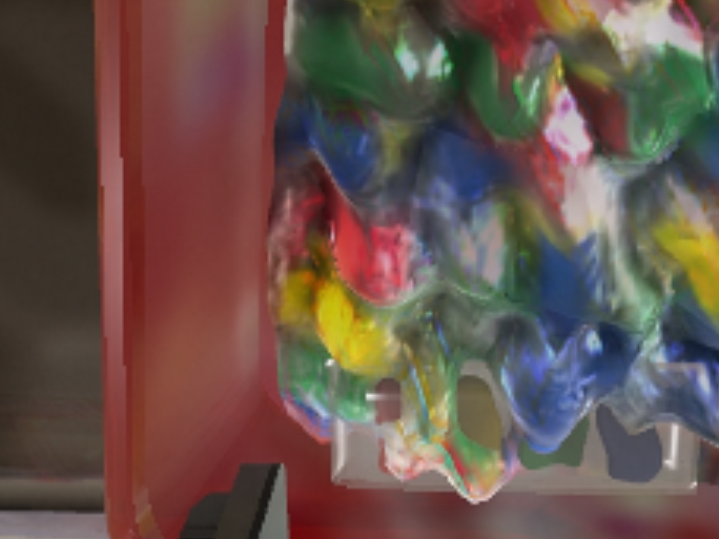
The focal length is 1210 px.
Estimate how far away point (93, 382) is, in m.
0.270
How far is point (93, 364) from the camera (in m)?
0.268
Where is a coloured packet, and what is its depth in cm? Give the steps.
Position in the image: (613, 241)
Edges: (581, 321), (614, 160)
Size in the image = √((614 - 581)² + (321 - 160)²) = 164 px
Actual size ≈ 3.1 cm
Depth = focal length × actual size / size in the image = 1210 × 3.1 / 164 = 22.9 cm
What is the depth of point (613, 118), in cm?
22.2
